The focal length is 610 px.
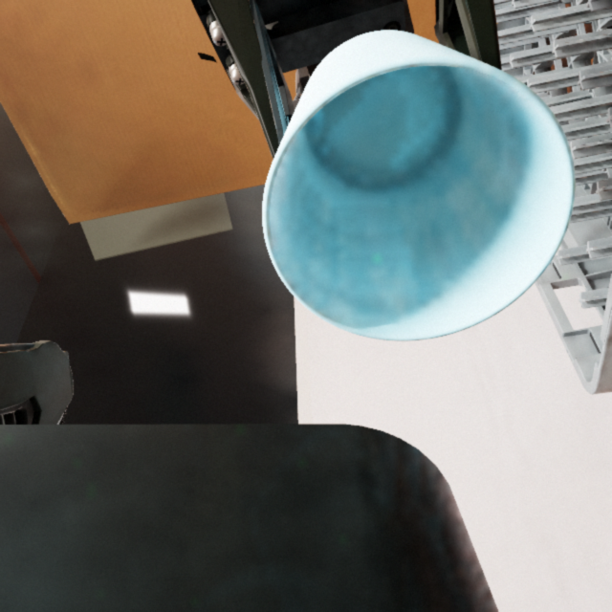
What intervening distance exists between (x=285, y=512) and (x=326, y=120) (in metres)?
0.210

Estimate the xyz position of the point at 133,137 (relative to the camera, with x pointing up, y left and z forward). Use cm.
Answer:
(27.7, 28.3, 100.1)

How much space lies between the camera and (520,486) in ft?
1.912

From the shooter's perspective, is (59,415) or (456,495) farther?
(456,495)

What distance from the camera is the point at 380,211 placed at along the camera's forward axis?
219mm

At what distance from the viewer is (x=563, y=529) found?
0.546 meters

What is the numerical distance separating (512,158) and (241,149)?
0.889 m

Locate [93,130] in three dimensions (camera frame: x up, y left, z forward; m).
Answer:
(0.285, 0.345, 0.992)

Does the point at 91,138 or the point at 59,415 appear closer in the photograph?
the point at 59,415

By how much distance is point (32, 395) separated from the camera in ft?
0.308

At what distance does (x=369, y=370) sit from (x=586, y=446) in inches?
9.56

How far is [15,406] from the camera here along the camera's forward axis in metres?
0.091

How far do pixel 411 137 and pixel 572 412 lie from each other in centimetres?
50.0

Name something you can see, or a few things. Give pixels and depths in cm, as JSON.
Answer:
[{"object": "blue cup", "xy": [394, 157], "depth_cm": 22.7}]

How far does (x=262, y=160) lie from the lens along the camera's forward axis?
103.5 centimetres

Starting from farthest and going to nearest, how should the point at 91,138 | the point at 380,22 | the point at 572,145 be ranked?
the point at 91,138 > the point at 572,145 > the point at 380,22

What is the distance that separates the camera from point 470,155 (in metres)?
0.205

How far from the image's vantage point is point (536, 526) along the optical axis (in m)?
0.552
